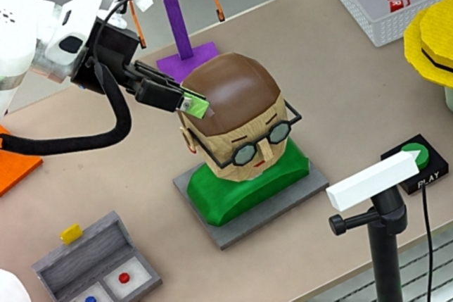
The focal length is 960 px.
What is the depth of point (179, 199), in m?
1.545
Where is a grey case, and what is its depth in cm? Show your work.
Pixel: (72, 261)
Endpoints: (52, 299), (133, 243)
Size in the image = √((133 − 52)² + (299 − 243)²) = 98 px
Physical size ≈ 14.6 cm
Depth = focal length × physical size / size in the image = 960 × 14.6 / 98 = 143.0 cm
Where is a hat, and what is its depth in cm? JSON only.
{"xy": [439, 45], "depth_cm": 145.0}
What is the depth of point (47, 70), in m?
1.168
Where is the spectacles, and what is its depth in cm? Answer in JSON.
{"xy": [276, 131], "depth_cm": 136.0}
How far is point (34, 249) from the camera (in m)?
1.519
